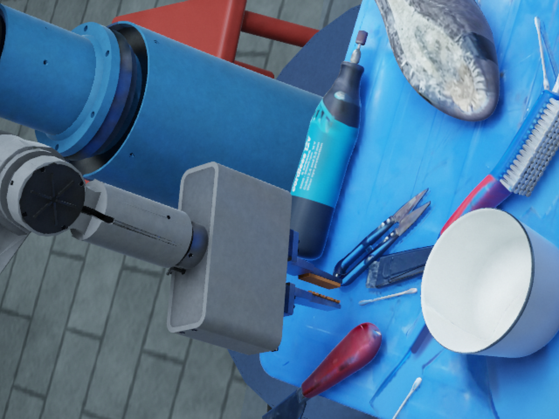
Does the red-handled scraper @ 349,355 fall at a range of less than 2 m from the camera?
Yes
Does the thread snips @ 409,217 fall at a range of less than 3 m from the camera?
Yes
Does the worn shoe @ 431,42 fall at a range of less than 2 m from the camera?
Yes
